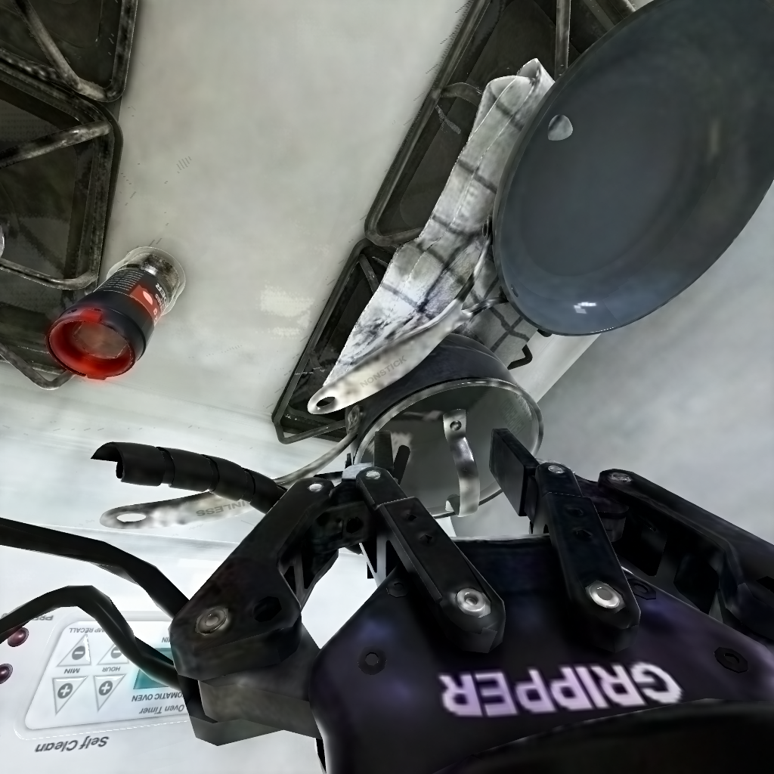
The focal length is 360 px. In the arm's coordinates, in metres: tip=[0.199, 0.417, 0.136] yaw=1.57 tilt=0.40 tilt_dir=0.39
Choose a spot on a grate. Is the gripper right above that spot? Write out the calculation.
Grate: at (69, 137)
Going straight down, the gripper lands at: (395, 347)
Error right in the picture ≈ -0.174 m
Error up in the picture ≈ 0.113 m
Picture right, in the arm's axes = (cos(yaw), sin(yaw)) = (cos(1.57), sin(1.57)) = (0.001, 1.000)
Picture up, in the arm's axes = (-sin(yaw), cos(yaw)) = (-1.000, 0.001)
Move = error right × picture right + error up × picture up = -0.174 × (0.001, 1.000) + 0.113 × (-1.000, 0.001) = (-0.113, -0.174) m
New position = tip + move = (0.199, 0.417) + (-0.113, -0.174) = (0.086, 0.243) m
Distance to move = √((-0.113)² + (-0.174)²) = 0.207 m
Lined up (within 0.02 m)? 0.207 ≥ 0.02, so no
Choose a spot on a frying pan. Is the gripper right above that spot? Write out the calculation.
Frying pan: at (686, 132)
Going straight down, the gripper lands at: (395, 347)
Error right in the picture ≈ 0.229 m
Error up in the picture ≈ 0.115 m
Picture right, in the arm's axes = (cos(yaw), sin(yaw)) = (cos(1.57), sin(1.57)) = (0.001, 1.000)
Picture up, in the arm's axes = (-sin(yaw), cos(yaw)) = (-1.000, 0.001)
Move = error right × picture right + error up × picture up = 0.229 × (0.001, 1.000) + 0.115 × (-1.000, 0.001) = (-0.115, 0.229) m
New position = tip + move = (0.199, 0.417) + (-0.115, 0.229) = (0.084, 0.646) m
Distance to move = √((-0.115)² + 0.229²) = 0.256 m
Lined up (within 0.02 m)? 0.256 ≥ 0.02, so no
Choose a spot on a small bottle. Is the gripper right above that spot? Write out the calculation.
Small bottle: at (113, 332)
Going straight down, the gripper lands at: (395, 347)
Error right in the picture ≈ -0.163 m
Error up in the picture ≈ 0.025 m
Picture right, in the arm's axes = (cos(yaw), sin(yaw)) = (cos(1.57), sin(1.57)) = (0.001, 1.000)
Picture up, in the arm's axes = (-sin(yaw), cos(yaw)) = (-1.000, 0.001)
Move = error right × picture right + error up × picture up = -0.163 × (0.001, 1.000) + 0.025 × (-1.000, 0.001) = (-0.025, -0.163) m
New position = tip + move = (0.199, 0.417) + (-0.025, -0.163) = (0.174, 0.254) m
Distance to move = √((-0.025)² + (-0.163)²) = 0.165 m
Lined up (within 0.02 m)? 0.165 ≥ 0.02, so no
